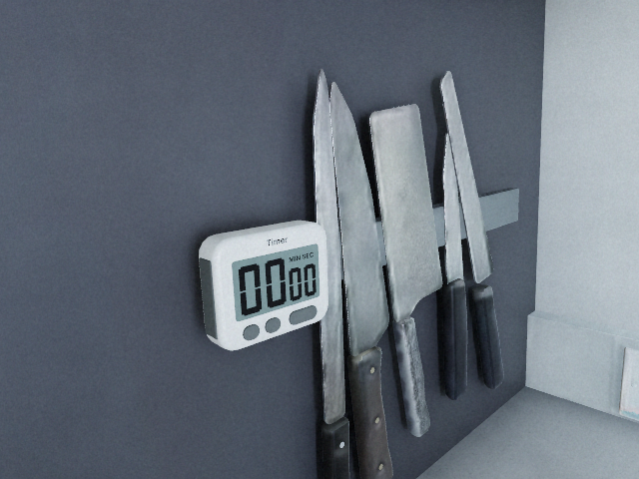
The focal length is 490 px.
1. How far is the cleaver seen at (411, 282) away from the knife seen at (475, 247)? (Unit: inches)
4.2 inches
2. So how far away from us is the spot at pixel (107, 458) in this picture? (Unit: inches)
I'd estimate 10.6 inches.
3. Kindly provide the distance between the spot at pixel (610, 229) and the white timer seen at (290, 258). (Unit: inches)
I get 17.4 inches.
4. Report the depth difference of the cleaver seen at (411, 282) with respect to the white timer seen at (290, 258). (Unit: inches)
5.0 inches more distance.
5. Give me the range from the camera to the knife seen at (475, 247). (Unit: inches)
19.1 inches from the camera.
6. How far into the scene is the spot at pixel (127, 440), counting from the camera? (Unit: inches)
Close to 10.9 inches.
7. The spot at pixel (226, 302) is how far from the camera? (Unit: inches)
The camera is 10.4 inches from the spot at pixel (226, 302).
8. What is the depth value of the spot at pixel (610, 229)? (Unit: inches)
Depth: 21.9 inches.
